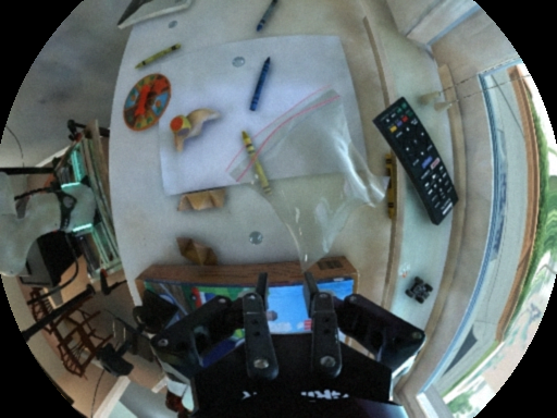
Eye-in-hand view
> Of the blind pull cord at (426, 100) and the round spinner at (156, 93), which lies nearer to the camera?
the blind pull cord
> Of the box at (168, 271) and the black remote at (428, 179), which lies nearer to the camera?
the black remote
> Of the spot at pixel (198, 176) and the clear plastic bag at (284, 162), which lies nearer to the camera?
the clear plastic bag at (284, 162)
> Of the spot at pixel (316, 8) and the spot at pixel (300, 410), which lies nearer to the camera?
the spot at pixel (300, 410)
> What's the z-distance of the spot at pixel (387, 224) from the camera? I need it in millimeters.
about 254 mm
> Give me the range from the camera to the spot at pixel (291, 23). I need it in millimeters.
about 209 mm
> the spot at pixel (289, 243) further than 100 mm from cam
yep
